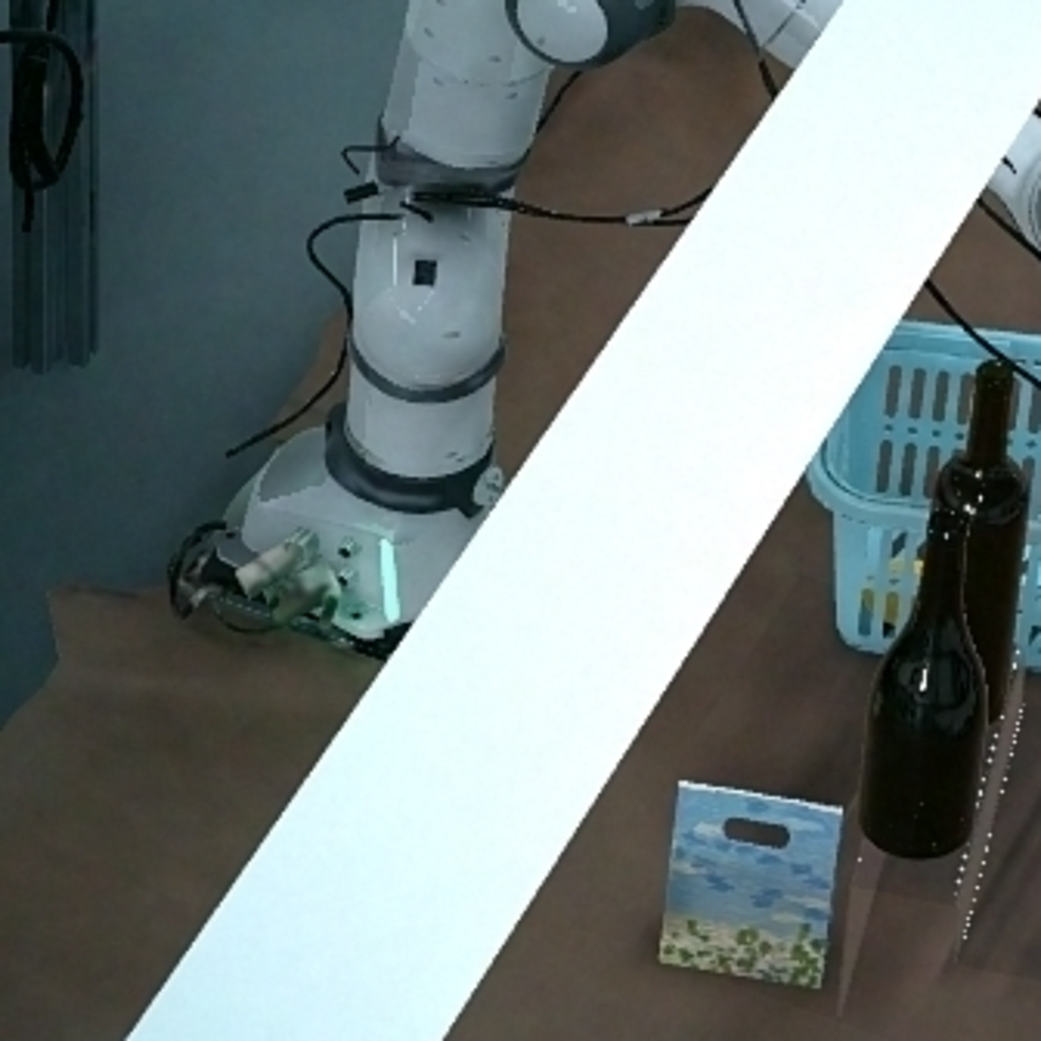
How wide should I open the fingers to get around the blue gift packaging @ (779, 921)? Use metres.
=> around 0.12 m
In the actual world, the dark wine bottle @ (931, 726) is how far from the blue gift packaging @ (779, 921)? Use metres.
=> around 0.25 m
Let me know the depth of the dark wine bottle @ (931, 726). Use metres.
=> around 4.44 m
What distance is the blue gift packaging @ (779, 921) from the camera at? Use metres.
=> around 4.60 m
